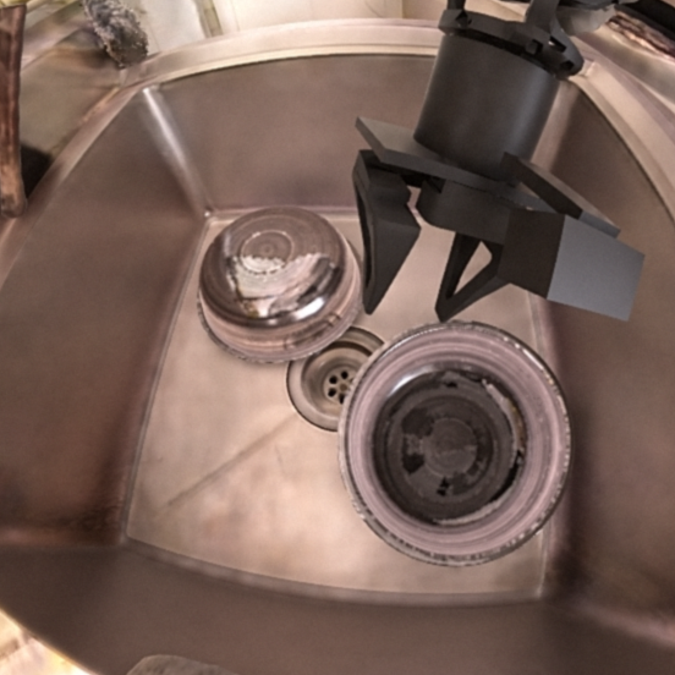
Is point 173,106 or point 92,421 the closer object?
point 92,421

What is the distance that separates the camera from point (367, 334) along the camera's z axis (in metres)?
0.39

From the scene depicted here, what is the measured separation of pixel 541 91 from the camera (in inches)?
4.20

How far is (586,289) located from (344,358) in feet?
1.11

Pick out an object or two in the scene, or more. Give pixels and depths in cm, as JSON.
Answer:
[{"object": "steel bowl", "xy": [284, 296], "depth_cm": 34.0}]

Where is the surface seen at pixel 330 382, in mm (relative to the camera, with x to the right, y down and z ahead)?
(-7, 50, 408)

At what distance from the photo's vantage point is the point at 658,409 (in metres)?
0.17

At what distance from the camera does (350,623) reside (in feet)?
0.68

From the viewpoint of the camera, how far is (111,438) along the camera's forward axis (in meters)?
0.30

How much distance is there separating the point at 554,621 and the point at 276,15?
3.936ft

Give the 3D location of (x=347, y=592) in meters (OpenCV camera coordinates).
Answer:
(0.015, 0.224, 0.266)

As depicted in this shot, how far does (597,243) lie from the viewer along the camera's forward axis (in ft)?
0.26

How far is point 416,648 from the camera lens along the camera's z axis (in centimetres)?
16.2

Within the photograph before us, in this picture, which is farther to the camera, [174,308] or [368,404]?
[174,308]

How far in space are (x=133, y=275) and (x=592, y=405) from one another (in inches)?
17.83

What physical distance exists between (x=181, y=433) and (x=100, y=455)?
89mm

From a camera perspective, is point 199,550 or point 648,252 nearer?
point 648,252

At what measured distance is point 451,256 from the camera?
0.22 metres
